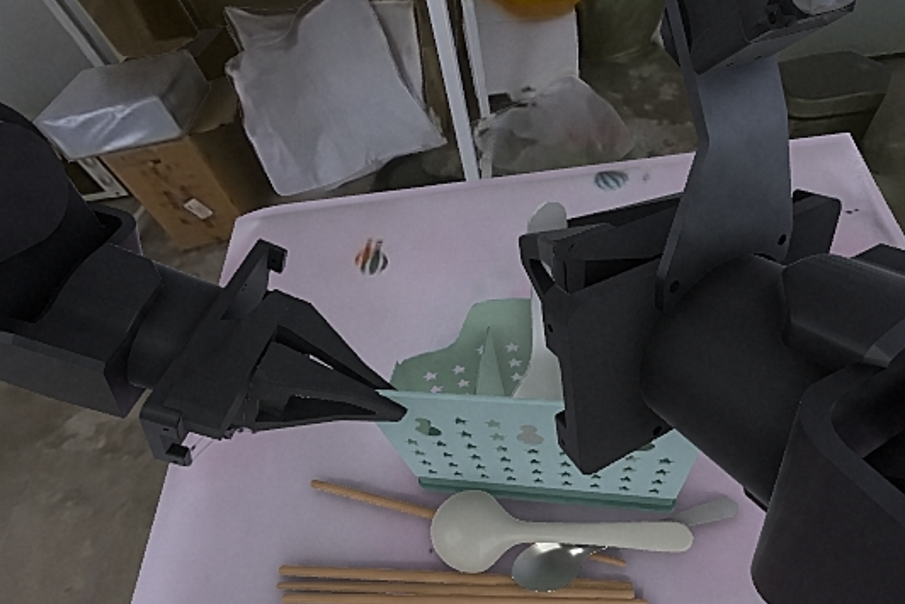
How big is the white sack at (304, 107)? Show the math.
Actual size ~ 47.9 cm
Opposite edges: (248, 137), (394, 60)
Size in the image = sqrt((394 - 248)**2 + (137 - 60)**2) = 165 px
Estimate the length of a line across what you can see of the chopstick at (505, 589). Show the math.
Actual size ~ 24.5 cm
Opposite edges: (277, 584), (634, 593)
Size in the image = sqrt((634 - 277)**2 + (593 - 584)**2) = 357 px
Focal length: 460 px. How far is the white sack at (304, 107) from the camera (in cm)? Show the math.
Depth = focal length * actual size / size in the image = 460 * 47.9 / 165 = 133.5 cm
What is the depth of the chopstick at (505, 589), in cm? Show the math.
Depth = focal length * actual size / size in the image = 460 * 24.5 / 357 = 31.6 cm
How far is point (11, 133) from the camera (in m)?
0.156
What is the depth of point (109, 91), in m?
1.144
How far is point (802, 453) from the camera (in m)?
0.081
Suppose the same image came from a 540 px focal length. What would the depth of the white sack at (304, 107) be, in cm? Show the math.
Depth = focal length * actual size / size in the image = 540 * 47.9 / 165 = 156.8 cm
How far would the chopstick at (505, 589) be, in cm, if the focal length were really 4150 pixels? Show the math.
Depth = focal length * actual size / size in the image = 4150 * 24.5 / 357 = 284.8 cm
